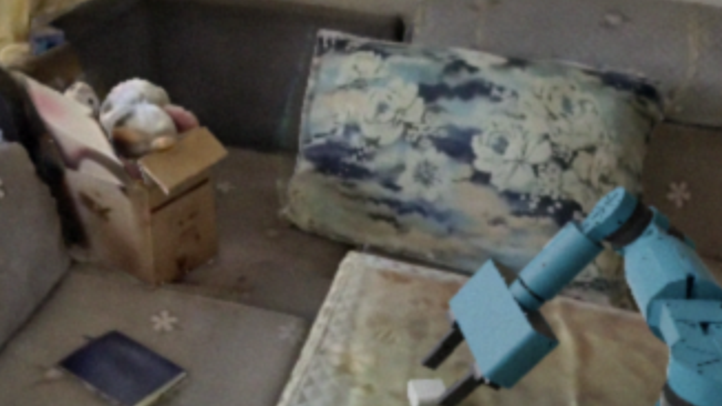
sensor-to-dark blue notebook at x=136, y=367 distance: 1.36 meters.
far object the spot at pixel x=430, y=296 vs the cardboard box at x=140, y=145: The cardboard box at x=140, y=145.
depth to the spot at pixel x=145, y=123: 1.45 meters.
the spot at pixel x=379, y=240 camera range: 1.79 meters.
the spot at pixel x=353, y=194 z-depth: 1.80 meters.
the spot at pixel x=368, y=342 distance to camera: 1.04 meters.
